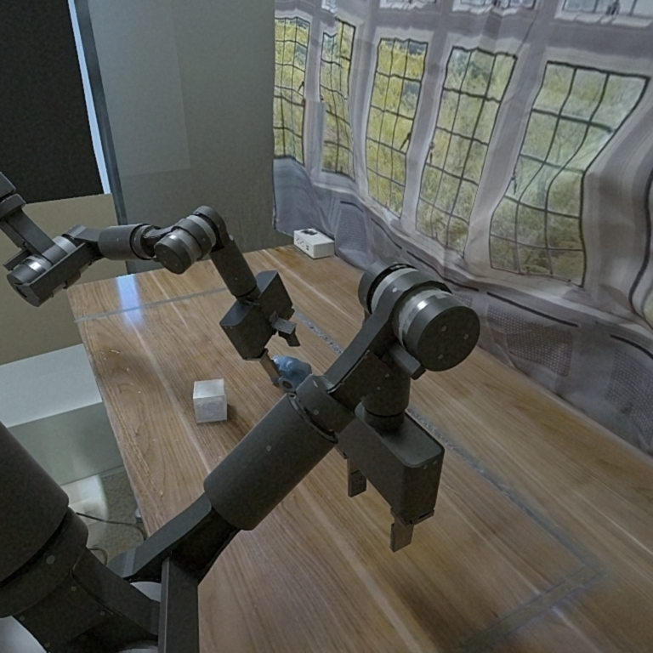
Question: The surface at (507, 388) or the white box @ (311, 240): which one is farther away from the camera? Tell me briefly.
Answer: The white box @ (311, 240), I'd say.

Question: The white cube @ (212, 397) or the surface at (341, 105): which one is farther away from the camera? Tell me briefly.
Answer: The surface at (341, 105), I'd say.

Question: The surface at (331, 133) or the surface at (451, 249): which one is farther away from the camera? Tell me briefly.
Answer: The surface at (331, 133), I'd say.

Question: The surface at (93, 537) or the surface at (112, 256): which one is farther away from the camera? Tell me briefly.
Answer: The surface at (93, 537), I'd say.

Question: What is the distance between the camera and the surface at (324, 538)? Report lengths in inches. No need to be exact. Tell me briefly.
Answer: I'd estimate 29 in.

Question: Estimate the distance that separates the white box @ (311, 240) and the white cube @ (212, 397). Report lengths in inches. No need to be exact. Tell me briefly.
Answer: About 31 in.

